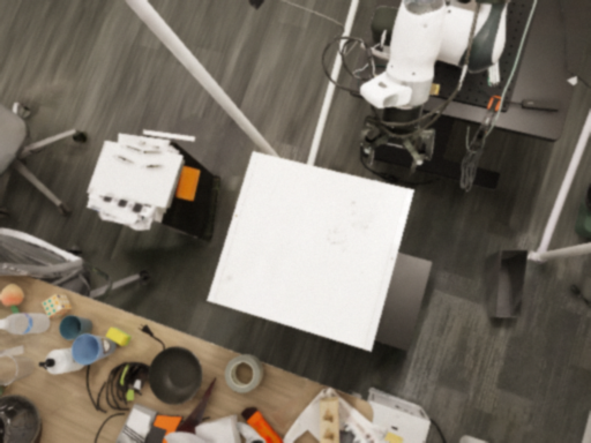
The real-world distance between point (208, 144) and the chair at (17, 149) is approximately 0.83 meters.
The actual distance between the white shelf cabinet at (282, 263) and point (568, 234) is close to 1.72 meters.
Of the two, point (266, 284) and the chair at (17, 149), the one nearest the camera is point (266, 284).
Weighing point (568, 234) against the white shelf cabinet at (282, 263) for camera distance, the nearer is the white shelf cabinet at (282, 263).
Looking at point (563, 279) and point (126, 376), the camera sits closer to point (126, 376).
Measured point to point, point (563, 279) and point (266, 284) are 1.70 meters apart.
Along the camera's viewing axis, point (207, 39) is 2.62 meters out.
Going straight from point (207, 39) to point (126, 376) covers 1.74 meters.
